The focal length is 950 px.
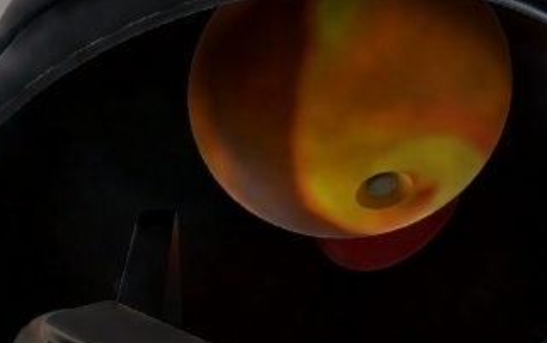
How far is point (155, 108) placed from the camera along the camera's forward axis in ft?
0.873

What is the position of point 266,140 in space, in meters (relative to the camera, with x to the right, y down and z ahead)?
(-0.001, -0.007, 0.203)

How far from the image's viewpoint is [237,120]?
205mm

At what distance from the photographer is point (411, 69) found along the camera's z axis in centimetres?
19.6

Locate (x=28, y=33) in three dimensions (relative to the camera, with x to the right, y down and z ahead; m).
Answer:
(-0.049, -0.028, 0.189)

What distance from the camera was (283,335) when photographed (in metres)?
0.303

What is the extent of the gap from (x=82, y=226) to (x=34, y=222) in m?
0.018

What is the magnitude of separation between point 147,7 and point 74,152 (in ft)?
0.359

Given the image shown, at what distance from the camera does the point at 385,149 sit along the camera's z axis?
0.201 meters

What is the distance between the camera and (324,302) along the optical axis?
0.305m

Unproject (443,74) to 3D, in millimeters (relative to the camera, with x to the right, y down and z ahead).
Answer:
(36, -20, 199)

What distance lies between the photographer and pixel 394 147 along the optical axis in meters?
0.201

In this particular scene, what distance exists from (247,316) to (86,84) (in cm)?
9.4

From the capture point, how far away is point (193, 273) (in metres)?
0.301

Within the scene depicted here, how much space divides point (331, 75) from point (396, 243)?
8.4cm

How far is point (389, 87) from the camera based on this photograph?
0.195m
